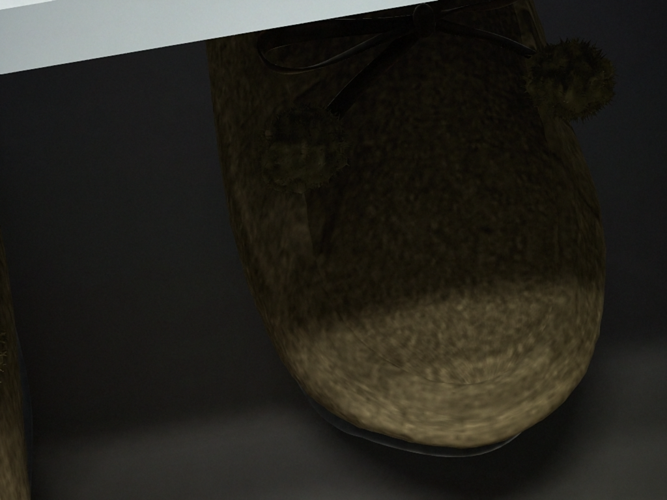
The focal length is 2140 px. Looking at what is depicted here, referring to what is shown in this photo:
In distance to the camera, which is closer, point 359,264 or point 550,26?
point 359,264

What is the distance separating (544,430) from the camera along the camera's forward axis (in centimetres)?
51.2

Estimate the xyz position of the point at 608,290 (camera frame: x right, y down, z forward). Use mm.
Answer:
(69, 10, 537)

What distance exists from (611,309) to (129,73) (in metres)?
0.155

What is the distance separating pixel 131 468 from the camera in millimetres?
513

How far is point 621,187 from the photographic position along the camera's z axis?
55.8 cm

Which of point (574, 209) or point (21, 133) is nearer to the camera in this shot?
point (574, 209)

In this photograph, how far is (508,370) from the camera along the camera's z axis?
1.502 feet

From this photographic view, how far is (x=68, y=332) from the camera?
540 mm

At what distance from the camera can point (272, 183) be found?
1.548ft

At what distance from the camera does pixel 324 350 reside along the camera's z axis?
1.554ft

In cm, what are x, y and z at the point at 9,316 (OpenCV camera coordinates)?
(-7.3, 1.5, 48.5)

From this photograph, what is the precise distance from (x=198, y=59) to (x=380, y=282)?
5.80 inches

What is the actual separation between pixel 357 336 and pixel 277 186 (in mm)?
38

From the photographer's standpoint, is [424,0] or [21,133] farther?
[21,133]

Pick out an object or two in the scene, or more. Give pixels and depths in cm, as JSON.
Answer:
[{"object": "brown slipper", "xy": [474, 237], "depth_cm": 47.4}]

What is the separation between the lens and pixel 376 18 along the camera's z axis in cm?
49.4

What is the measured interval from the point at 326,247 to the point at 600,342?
8.4cm
